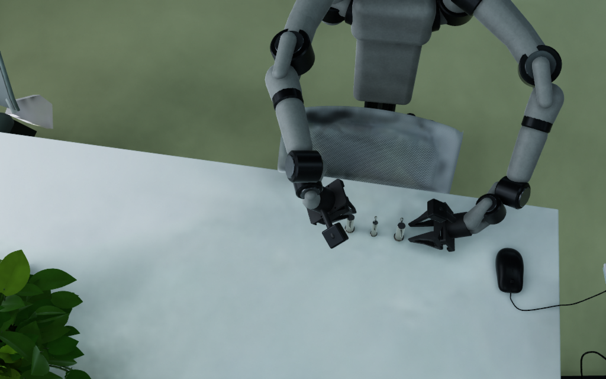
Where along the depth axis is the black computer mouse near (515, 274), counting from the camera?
The camera is 1.47 metres from the black computer mouse near (515, 274).
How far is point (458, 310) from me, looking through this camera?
Roughly 1.46 metres.
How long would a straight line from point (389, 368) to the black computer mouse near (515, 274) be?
roughly 0.37 metres
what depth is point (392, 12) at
1.49 metres, roughly.
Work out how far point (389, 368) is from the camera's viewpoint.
It's about 1.40 metres away.
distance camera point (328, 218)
Close to 1.35 metres.
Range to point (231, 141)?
2.59 metres, roughly.
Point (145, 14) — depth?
The camera is 2.95 metres from point (145, 14).
